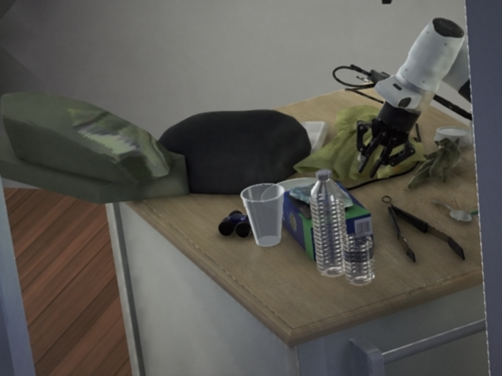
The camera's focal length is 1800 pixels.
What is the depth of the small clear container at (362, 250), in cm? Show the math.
True size ≈ 10.1 cm
Edge pixels: (356, 233), (361, 285)
Apparent size = sqrt((361 - 356)^2 + (285 - 233)^2) = 52 px
Distance from the camera = focal length * true size / apparent size = 1800 * 10.1 / 52 = 349.6 cm
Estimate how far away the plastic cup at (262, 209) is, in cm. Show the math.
True size ≈ 12.8 cm
Edge pixels: (262, 183), (262, 246)
Apparent size = 246 - 183 = 63 px
Distance from the camera = focal length * true size / apparent size = 1800 * 12.8 / 63 = 365.7 cm
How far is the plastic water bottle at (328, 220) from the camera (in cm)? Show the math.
True size ≈ 19.5 cm
Edge pixels: (324, 180), (335, 277)
Apparent size = sqrt((335 - 324)^2 + (277 - 180)^2) = 98 px
Distance from the camera = focal length * true size / apparent size = 1800 * 19.5 / 98 = 358.2 cm
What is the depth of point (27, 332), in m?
3.52
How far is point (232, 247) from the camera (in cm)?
362.3
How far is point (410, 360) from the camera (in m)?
3.43
